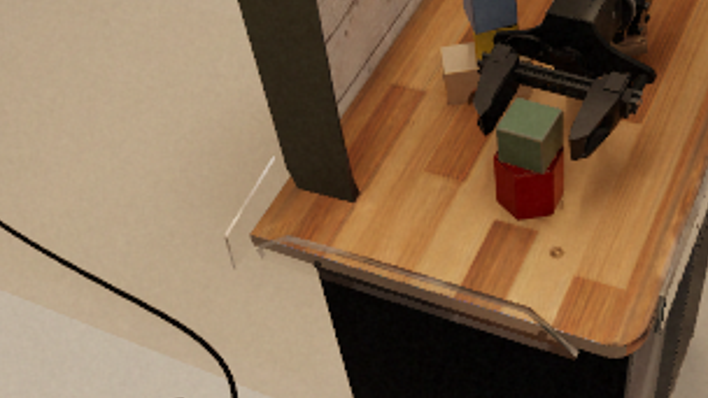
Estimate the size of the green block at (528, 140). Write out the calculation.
Physical size ≈ 3.9 cm
Opposite edges: (521, 167), (538, 102)
Size in pixels = √((538 − 521)² + (167 − 102)²) = 67 px
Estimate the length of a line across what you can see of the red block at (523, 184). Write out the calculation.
Physical size ≈ 4.0 cm
Opposite edges: (496, 187), (563, 180)
Size in pixels = √((563 − 496)² + (187 − 180)²) = 67 px
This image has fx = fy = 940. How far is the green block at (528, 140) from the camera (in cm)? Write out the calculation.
Distance from the camera = focal length × physical size / size in pixels = 940 × 3.9 / 67 = 54.7 cm
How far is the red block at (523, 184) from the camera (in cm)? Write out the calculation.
Distance from the camera = focal length × physical size / size in pixels = 940 × 4.0 / 67 = 56.1 cm
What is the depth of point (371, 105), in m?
0.679
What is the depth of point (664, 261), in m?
0.544
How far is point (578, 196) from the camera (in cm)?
58.8
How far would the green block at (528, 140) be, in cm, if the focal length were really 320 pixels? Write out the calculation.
Distance from the camera = focal length × physical size / size in pixels = 320 × 3.9 / 67 = 18.6 cm
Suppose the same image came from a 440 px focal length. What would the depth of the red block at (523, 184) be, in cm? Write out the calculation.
Distance from the camera = focal length × physical size / size in pixels = 440 × 4.0 / 67 = 26.3 cm
